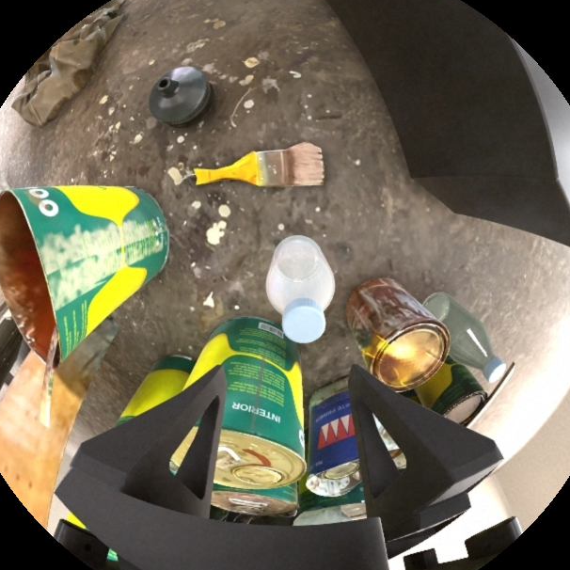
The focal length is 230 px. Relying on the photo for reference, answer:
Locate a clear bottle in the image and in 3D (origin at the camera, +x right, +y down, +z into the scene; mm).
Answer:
[313,275], at (24, -8, 196)

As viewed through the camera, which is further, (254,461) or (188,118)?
(188,118)

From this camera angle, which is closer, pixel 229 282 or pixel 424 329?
pixel 424 329

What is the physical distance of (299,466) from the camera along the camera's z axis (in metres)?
0.201

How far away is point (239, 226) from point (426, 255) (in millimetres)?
284

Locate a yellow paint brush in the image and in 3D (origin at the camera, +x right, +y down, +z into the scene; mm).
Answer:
(309,162), at (31, -153, 263)

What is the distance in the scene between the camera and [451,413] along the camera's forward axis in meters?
0.273

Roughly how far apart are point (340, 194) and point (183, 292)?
0.276 metres

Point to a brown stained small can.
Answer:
(371, 313)

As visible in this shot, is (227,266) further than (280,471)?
Yes

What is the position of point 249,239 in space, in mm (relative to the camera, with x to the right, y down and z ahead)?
(-49, -63, 316)

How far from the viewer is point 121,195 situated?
229 millimetres

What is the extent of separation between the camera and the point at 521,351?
0.392 m

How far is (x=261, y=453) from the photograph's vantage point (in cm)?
19.1

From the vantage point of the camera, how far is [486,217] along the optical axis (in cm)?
19.1

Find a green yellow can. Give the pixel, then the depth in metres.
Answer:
(54, 278), 0.124 metres

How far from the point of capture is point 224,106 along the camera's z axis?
246 mm

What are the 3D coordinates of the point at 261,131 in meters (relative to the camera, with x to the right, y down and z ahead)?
(-0.032, -0.202, 0.261)

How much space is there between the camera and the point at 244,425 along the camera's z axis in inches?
7.08

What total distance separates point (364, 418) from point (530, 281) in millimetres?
578

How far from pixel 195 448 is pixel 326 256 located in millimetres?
286
